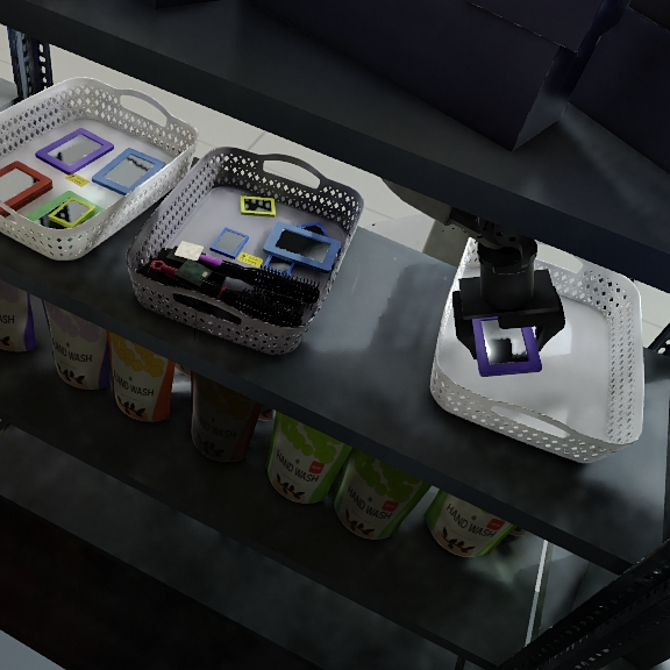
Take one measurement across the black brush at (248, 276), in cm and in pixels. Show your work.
Real size ≈ 23.6 cm
Edge pixels: (160, 250), (318, 297)
Size in pixels = √((318 − 160)² + (297 − 250)²) = 165 px
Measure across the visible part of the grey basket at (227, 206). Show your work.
Real size ≈ 27.2 cm
Edge pixels: (159, 205), (333, 281)
Size in pixels = √((333 − 159)² + (281 − 205)²) = 190 px
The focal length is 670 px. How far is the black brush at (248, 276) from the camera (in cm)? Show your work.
Depth = focal length × real size / size in pixels = 670 × 23.6 / 165 = 95.8 cm
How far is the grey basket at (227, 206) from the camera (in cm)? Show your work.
Depth = focal length × real size / size in pixels = 670 × 27.2 / 190 = 95.9 cm
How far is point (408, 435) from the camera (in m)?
0.83
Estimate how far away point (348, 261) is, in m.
1.02
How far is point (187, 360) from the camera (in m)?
0.87
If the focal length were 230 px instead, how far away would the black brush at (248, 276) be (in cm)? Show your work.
Depth = focal length × real size / size in pixels = 230 × 23.6 / 165 = 32.9 cm
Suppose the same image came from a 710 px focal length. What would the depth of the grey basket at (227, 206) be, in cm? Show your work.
Depth = focal length × real size / size in pixels = 710 × 27.2 / 190 = 101.6 cm
